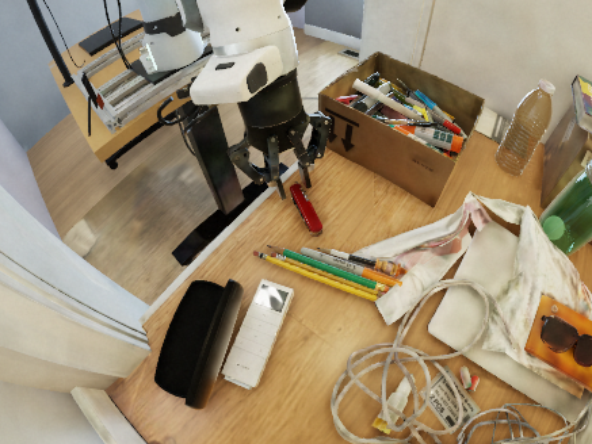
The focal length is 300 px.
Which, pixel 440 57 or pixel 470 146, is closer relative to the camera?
pixel 470 146

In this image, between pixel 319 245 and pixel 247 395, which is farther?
pixel 319 245

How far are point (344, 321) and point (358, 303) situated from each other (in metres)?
0.03

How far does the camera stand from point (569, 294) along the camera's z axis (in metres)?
0.31

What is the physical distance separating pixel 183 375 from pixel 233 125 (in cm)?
155.4

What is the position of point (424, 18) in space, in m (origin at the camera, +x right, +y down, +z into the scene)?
(0.274, -0.439, 0.501)

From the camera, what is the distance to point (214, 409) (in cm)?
30.0

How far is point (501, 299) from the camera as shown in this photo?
33.0 cm

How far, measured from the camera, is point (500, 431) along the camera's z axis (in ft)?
0.83

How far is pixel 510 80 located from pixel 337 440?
71.8cm

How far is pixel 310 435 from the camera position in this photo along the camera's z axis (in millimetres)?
282

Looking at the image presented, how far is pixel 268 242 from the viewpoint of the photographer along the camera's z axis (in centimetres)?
41.6

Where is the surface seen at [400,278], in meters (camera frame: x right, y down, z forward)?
(0.135, 0.073, 0.371)

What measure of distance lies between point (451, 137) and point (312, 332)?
0.35 m

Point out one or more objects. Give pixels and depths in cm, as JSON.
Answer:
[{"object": "black glasses case", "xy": [194, 349], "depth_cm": 33.8}, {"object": "red pocketknife", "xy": [316, 230], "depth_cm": 40.2}, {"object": "brown storage box", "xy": [424, 180], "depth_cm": 40.5}, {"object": "white cloth", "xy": [515, 301], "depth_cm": 32.2}, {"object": "tangled cables", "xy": [524, 443], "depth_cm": 20.7}]

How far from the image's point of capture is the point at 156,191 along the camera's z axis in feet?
4.71

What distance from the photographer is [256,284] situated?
38.4 cm

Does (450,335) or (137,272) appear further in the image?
(137,272)
